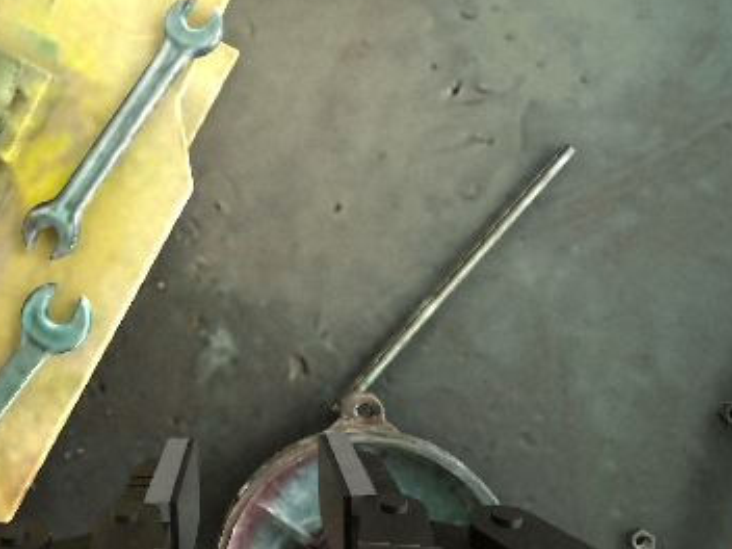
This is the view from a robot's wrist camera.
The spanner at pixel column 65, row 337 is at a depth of 19 cm.
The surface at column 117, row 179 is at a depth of 20 cm.
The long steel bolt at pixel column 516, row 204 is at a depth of 25 cm.
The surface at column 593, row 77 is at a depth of 26 cm.
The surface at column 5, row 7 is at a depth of 20 cm.
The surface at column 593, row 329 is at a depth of 26 cm.
